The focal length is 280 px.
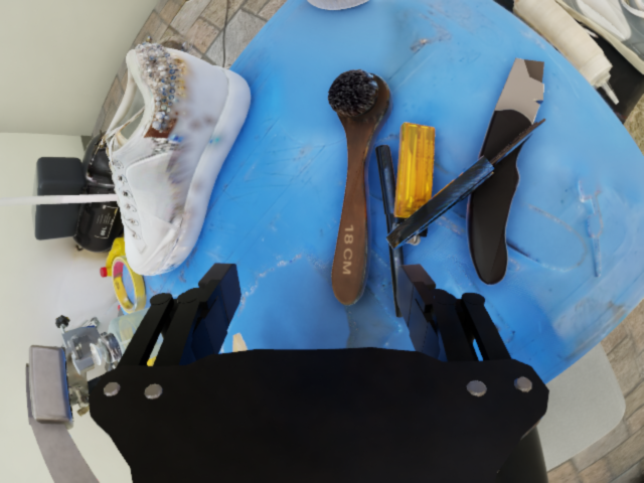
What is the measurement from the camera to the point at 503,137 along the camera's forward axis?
14.2 centimetres

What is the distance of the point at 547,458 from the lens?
35.0 cm

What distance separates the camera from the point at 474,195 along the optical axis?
15.5cm

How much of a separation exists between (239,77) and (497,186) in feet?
0.78

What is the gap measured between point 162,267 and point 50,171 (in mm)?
1013

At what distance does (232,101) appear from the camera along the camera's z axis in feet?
0.73

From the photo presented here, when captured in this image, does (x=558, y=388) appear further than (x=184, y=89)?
Yes

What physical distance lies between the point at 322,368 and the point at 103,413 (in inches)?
1.74

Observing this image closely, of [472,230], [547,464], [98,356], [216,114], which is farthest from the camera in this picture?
[547,464]

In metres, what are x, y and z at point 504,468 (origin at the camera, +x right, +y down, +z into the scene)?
(0.234, 0.291, 0.225)

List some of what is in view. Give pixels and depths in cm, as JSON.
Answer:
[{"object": "yellow tape roll", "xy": [118, 276], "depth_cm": 38.8}, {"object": "white sneaker", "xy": [189, 121], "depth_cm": 20.0}, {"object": "black pen", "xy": [381, 161], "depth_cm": 18.8}, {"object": "dark wooden shoe brush", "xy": [367, 95], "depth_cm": 16.8}, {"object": "black thread snipper", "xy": [423, 218], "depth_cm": 15.2}]

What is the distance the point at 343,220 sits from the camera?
201 millimetres

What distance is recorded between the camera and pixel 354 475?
2.9 cm

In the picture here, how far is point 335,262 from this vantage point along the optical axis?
8.17 inches

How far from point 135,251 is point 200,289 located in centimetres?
25.2

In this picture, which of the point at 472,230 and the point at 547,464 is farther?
the point at 547,464

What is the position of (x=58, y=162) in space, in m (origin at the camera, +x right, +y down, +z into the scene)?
(-1.068, -0.321, 0.763)

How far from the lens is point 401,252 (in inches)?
7.58
